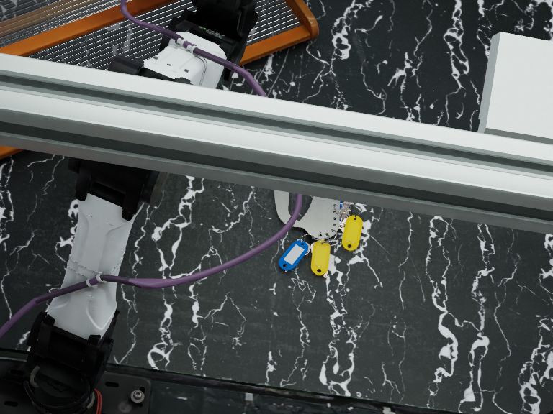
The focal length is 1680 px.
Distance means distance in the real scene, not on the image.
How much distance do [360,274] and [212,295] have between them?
190 mm

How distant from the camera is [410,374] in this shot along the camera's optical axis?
202.9cm

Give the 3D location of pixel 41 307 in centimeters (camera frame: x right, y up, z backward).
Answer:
(-28.0, -12.1, -200.2)

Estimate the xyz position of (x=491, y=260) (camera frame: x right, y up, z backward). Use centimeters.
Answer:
(27.3, -6.8, -213.2)

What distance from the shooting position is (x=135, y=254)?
6.756 ft

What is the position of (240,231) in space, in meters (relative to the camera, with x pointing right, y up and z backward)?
(-0.045, -0.030, -2.099)

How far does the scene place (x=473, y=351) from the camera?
2059 mm

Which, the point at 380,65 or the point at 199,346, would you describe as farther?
the point at 380,65

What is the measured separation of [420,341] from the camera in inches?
80.88

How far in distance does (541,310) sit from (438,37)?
0.431m

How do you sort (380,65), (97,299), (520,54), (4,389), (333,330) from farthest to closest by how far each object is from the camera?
(380,65) > (333,330) > (4,389) > (97,299) > (520,54)

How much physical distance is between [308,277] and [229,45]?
362 millimetres

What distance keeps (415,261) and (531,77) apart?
3.585ft

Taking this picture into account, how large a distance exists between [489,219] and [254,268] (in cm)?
107.8

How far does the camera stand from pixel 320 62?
7.405 feet

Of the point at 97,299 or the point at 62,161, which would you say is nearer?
the point at 97,299

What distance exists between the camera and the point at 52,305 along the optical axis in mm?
1795

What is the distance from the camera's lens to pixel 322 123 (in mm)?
987

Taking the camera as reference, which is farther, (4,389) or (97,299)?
(4,389)

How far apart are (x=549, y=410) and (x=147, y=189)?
649 millimetres

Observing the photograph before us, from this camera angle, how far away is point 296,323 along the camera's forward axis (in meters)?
2.042

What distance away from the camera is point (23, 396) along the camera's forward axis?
6.284ft

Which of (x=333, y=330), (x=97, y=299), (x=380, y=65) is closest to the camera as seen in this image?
(x=97, y=299)
